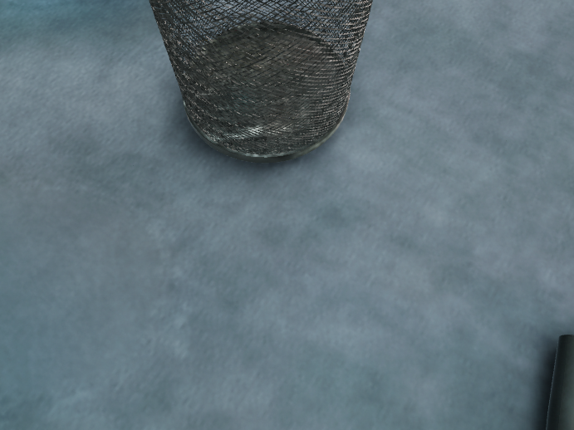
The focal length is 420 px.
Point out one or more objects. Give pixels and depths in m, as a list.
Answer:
- black mesh pen holder (252, 65): 0.210 m

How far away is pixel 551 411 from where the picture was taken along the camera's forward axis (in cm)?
15.2

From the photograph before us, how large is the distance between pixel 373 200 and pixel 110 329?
4.83 inches

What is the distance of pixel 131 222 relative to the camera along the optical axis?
182mm

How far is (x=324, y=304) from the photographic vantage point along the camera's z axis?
17.1cm

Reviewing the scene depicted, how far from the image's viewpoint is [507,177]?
193mm

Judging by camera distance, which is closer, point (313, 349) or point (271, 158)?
point (313, 349)

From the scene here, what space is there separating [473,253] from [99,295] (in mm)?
156

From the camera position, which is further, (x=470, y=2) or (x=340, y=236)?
(x=470, y=2)

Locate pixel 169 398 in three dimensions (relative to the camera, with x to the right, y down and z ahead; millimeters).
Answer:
(-44, 68, 157)

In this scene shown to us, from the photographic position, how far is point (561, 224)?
0.186 meters

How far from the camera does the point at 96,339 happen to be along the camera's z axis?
16.4cm

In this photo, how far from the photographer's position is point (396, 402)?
159 millimetres

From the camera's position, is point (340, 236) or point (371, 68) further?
point (371, 68)

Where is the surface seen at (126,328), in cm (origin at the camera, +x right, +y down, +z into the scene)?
(-6.4, 4.5, 16.5)

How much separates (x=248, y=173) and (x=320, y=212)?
3.7 centimetres

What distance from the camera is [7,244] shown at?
0.579 ft

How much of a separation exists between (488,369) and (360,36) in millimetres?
132
